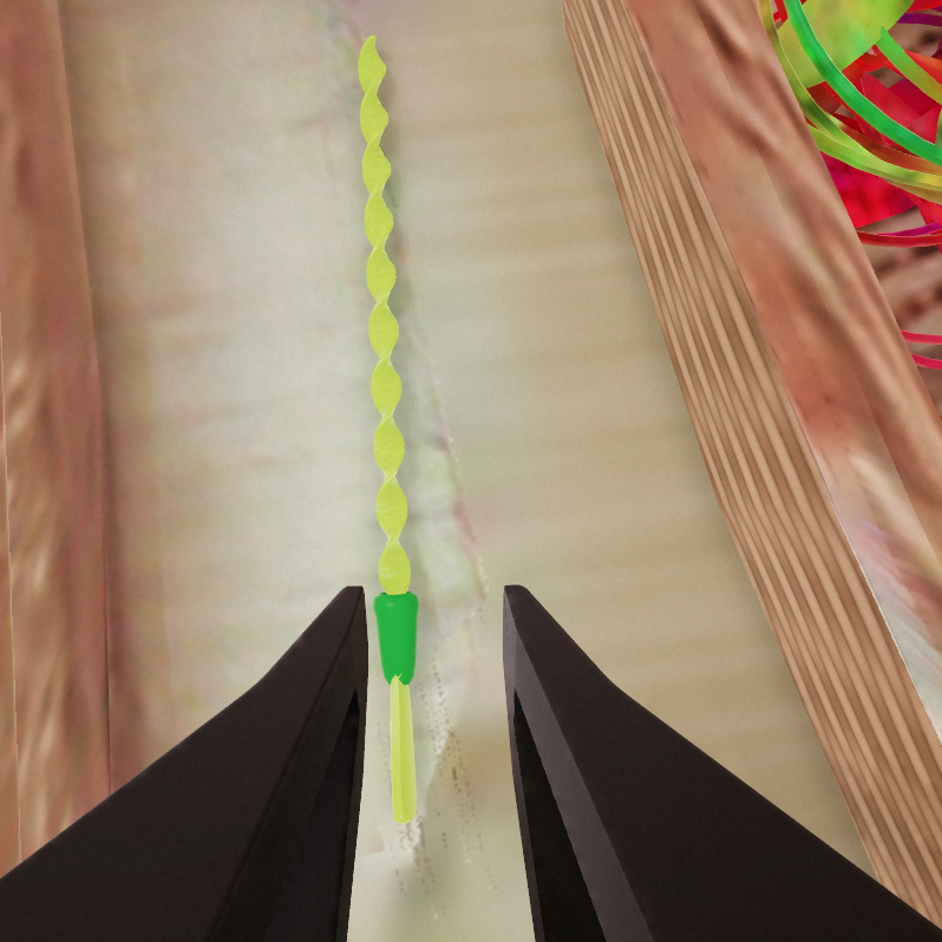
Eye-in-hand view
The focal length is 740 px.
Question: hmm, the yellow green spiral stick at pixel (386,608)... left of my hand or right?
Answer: left

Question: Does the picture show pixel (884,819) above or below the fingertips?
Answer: below

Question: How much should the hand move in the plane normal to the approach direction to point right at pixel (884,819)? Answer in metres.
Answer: right 0.123m, down 0.108m

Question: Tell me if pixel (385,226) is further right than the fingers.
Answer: no

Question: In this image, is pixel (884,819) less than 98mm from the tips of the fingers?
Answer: no

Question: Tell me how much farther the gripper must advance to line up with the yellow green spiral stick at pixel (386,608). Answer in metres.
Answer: 0.083m

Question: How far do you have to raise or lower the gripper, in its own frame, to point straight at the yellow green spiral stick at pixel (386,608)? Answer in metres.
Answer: down 0.070m

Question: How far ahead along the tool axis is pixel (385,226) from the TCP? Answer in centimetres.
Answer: 15.5cm

